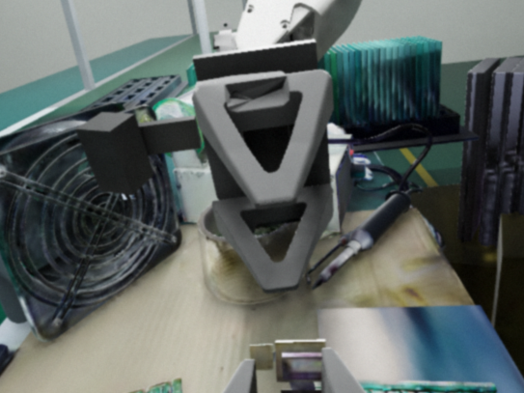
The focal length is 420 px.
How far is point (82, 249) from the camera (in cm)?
38.3
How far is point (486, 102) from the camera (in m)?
1.090
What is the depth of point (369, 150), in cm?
65.6
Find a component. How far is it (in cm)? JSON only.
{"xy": [302, 355], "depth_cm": 10.2}
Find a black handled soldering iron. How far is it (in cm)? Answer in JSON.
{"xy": [367, 238], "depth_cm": 40.2}
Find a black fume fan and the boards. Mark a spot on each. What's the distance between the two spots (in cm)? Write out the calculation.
Black fume fan: at (95, 235), depth: about 35.9 cm
Boards: at (413, 73), depth: about 64.7 cm
Gap across the image: about 41.7 cm
Depth gap = 64.7 - 35.9 = 28.8 cm
Distance = sqrt(gap across the image^2 + depth gap^2) = sqrt(41.7^2 + 28.8^2) = 50.7 cm
